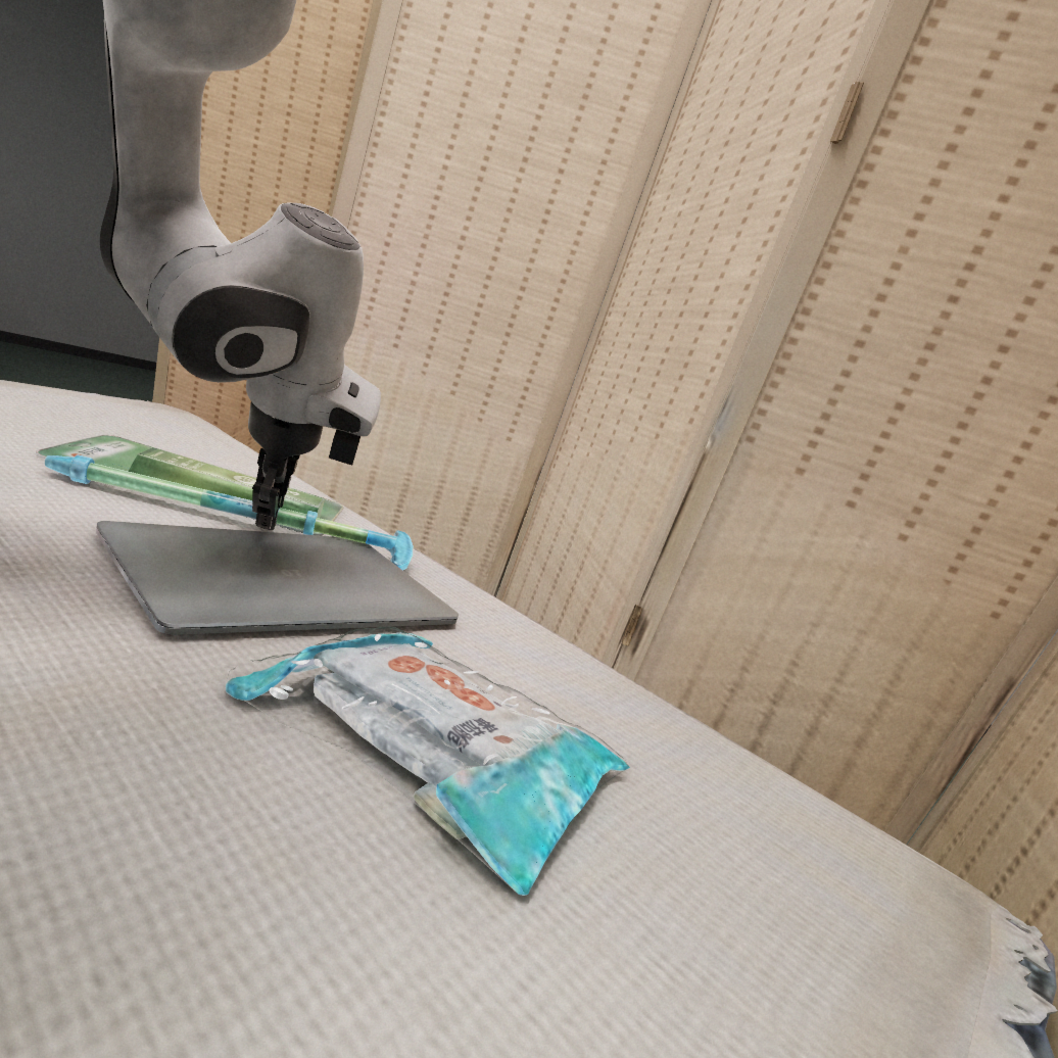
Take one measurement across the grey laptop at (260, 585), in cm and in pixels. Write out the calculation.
Real size ≈ 30.8 cm
Edge pixels: (123, 576), (440, 598)
Size in the image = √((440 - 123)² + (598 - 576)²) = 318 px
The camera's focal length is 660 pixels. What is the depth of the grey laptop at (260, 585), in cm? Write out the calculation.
Distance from the camera = focal length · real size / size in the image = 660 · 30.8 / 318 = 63.9 cm
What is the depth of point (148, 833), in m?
0.33
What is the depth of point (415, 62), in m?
1.17
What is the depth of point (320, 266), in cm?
53.3
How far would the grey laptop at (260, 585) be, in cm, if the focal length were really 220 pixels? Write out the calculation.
Distance from the camera = focal length · real size / size in the image = 220 · 30.8 / 318 = 21.3 cm
